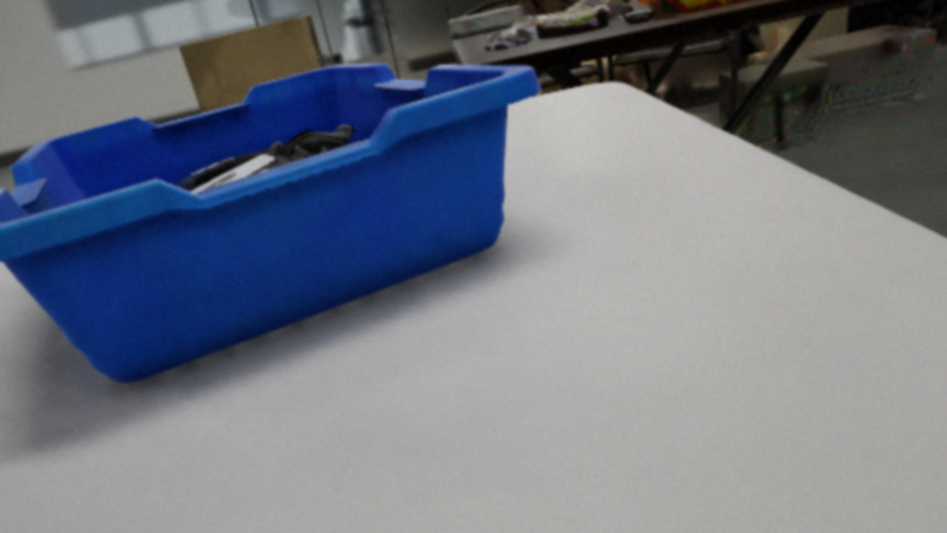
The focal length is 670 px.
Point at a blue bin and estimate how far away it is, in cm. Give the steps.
Position in the image: (126, 313)
Edge pixels: (20, 285), (507, 122)
Size in the image = √((507 − 20)² + (285 − 122)²) = 514 px
Physical size ≈ 20.0 cm
Depth = focal length × physical size ÷ size in the image = 670 × 20.0 ÷ 514 = 26.1 cm
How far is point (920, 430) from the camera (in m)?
0.162
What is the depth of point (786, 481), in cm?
15.7
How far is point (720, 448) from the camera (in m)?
0.171
